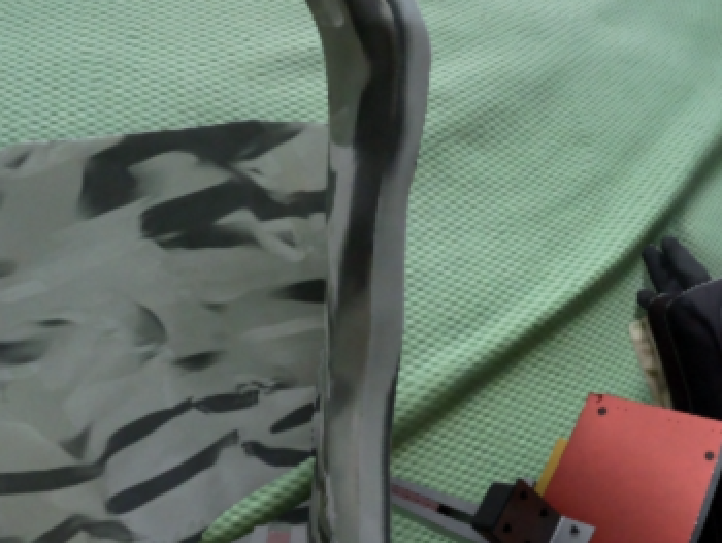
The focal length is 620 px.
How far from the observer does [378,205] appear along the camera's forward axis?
0.461ft

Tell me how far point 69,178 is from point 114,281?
0.067 m

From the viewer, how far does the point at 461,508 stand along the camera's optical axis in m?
0.295

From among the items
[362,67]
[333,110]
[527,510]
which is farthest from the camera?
[527,510]

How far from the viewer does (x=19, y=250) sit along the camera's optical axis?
0.302 meters

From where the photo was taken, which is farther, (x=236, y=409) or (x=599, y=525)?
(x=236, y=409)

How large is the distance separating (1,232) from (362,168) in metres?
0.253

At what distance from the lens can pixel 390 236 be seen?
0.142 metres

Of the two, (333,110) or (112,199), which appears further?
(112,199)

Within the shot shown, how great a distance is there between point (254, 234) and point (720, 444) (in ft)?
0.876

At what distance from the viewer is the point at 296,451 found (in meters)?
0.339

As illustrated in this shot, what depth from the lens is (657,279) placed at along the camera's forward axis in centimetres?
45.4

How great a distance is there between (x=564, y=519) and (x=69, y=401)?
249 millimetres

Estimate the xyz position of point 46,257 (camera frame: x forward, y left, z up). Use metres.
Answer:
(0.308, 0.169, 0.010)

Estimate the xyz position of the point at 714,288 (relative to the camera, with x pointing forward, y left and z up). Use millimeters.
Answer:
(406, -258, -8)

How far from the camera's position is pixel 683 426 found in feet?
0.852

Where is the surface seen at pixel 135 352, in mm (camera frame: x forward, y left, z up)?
(317, 121, -42)

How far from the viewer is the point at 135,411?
0.307 meters

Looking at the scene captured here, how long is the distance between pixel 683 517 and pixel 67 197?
35.0 centimetres

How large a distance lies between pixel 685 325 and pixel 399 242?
334 millimetres

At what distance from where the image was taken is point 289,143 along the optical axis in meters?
0.374

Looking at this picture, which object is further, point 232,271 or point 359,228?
point 232,271

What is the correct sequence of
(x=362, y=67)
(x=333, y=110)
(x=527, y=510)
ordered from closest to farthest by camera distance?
1. (x=362, y=67)
2. (x=333, y=110)
3. (x=527, y=510)
